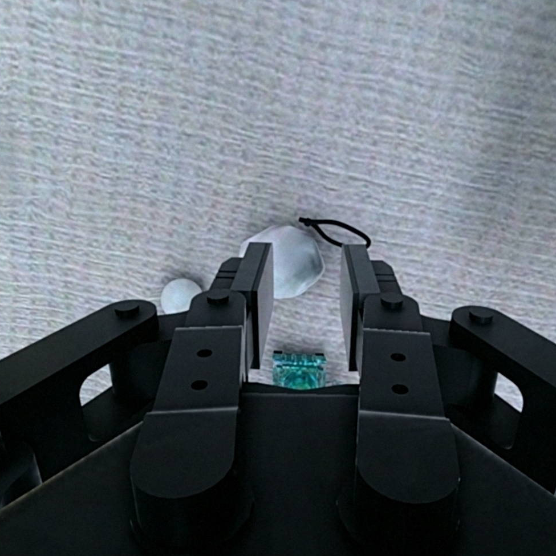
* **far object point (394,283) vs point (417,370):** Point (394,283).
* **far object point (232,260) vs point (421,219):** Point (421,219).
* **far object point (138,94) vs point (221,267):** Point (138,94).
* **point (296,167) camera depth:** 29.2 centimeters.
